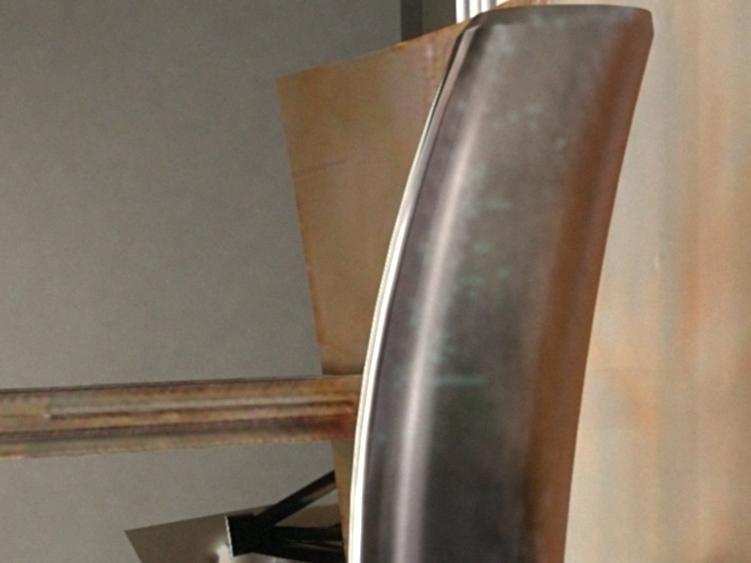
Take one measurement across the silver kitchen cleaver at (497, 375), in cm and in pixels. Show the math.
Actual size ≈ 2.7 cm
Edge pixels: (367, 354), (583, 389)
Apparent size = √((583 − 367)² + (389 − 354)²) = 219 px
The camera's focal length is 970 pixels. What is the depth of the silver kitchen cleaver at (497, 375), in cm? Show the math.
Distance = focal length × actual size ÷ apparent size = 970 × 2.7 ÷ 219 = 12.0 cm
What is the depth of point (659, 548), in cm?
28.7
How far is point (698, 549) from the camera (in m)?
0.265
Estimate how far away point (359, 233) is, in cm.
44.5
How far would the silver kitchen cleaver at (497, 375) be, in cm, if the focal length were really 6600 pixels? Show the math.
Distance = focal length × actual size ÷ apparent size = 6600 × 2.7 ÷ 219 = 81.4 cm
